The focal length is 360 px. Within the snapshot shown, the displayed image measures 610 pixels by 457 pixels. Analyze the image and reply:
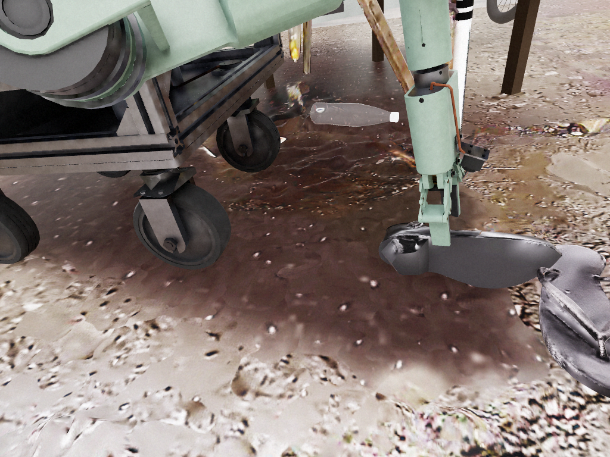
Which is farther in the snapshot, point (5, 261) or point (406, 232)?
point (5, 261)

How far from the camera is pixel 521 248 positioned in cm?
46.0

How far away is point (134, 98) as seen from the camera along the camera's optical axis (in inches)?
13.87

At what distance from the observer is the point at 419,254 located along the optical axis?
0.506 m

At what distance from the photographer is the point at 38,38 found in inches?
6.06

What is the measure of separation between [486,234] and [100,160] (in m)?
0.487

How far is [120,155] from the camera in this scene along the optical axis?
0.395 m

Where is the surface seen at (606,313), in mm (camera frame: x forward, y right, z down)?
(429, 363, 103)

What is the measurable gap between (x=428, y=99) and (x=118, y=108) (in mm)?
449

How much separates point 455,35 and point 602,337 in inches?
18.76

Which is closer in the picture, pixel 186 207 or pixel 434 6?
pixel 434 6

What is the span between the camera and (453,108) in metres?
0.384

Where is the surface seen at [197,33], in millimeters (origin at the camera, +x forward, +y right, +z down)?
(272, -82, -150)

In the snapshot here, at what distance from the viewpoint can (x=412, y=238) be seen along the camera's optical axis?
1.702 ft

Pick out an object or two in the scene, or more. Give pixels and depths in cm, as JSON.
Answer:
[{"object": "black shoe", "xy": [476, 268], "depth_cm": 49.2}, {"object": "clear plastic bottle", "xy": [320, 113], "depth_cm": 107.7}]

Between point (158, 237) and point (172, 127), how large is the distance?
210 mm

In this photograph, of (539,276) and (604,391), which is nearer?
(604,391)

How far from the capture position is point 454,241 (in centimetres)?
49.0
